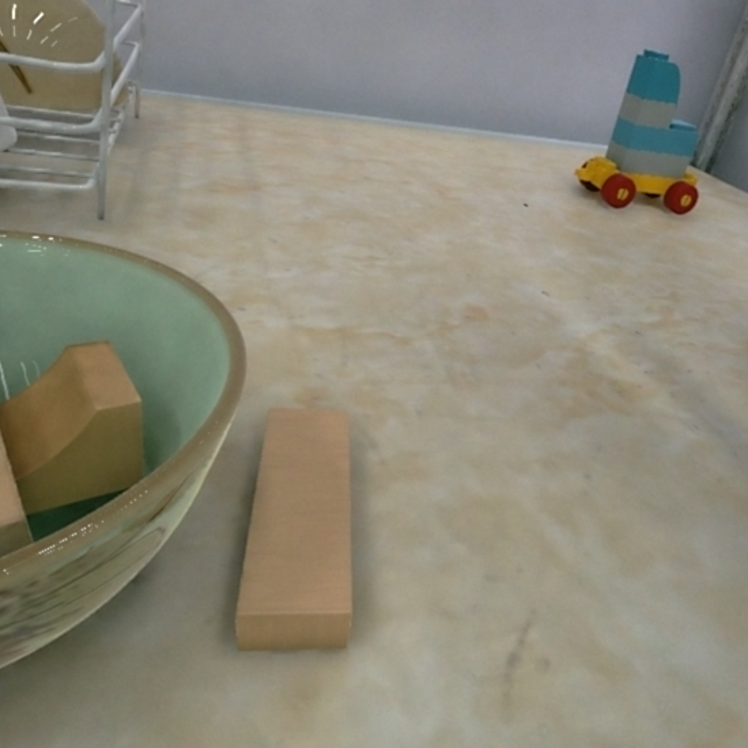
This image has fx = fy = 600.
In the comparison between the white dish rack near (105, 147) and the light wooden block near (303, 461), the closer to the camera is the light wooden block.
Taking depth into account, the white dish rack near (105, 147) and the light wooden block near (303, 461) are 23 cm apart.
